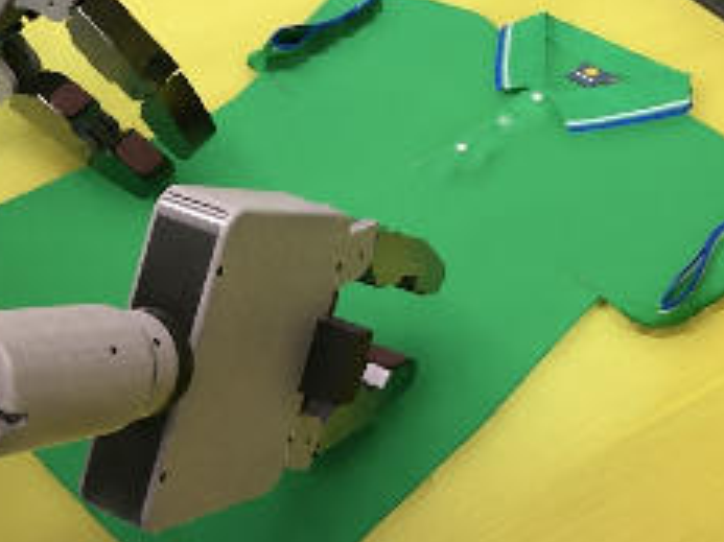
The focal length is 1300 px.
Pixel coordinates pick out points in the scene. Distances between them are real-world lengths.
The distance separating point (597,104) and point (440,95) is roughly 13.0 cm.
Measured from the camera, point (597,104) is 105.5 cm away.
Going straight from point (493,396) to point (484,211) covers 18.1 cm.
Point (440,95) appears at a camera distance of 107.9 cm.
The camera's distance to point (509,386) comes out to 84.2 cm.
